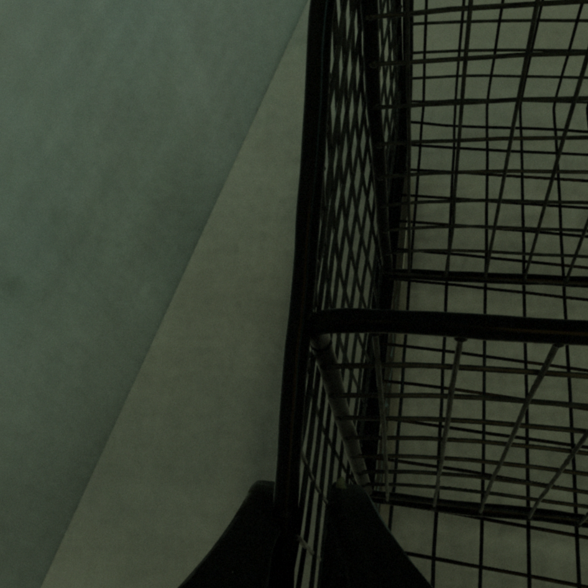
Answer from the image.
Q1. Looking at this photo, is the black wire rack @ 398,207 or point 261,335 farther from where the picture was taken?
A1. point 261,335

Q2. Looking at this photo, is point 423,257 or point 460,577 farther from where the picture was taken?
A2. point 423,257

Q3. Looking at this photo, is point 229,242 or point 89,73 farther from where the picture was taken?
A3. point 229,242

